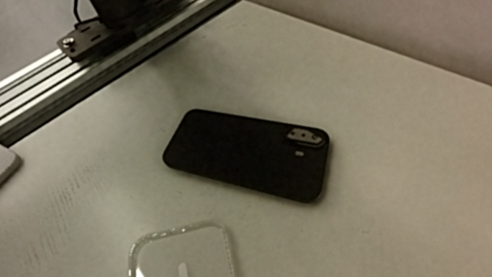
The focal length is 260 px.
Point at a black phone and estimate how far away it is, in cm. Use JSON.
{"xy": [295, 177], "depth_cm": 21.1}
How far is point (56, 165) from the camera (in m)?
0.280
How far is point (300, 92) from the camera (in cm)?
27.8
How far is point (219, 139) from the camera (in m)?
0.249
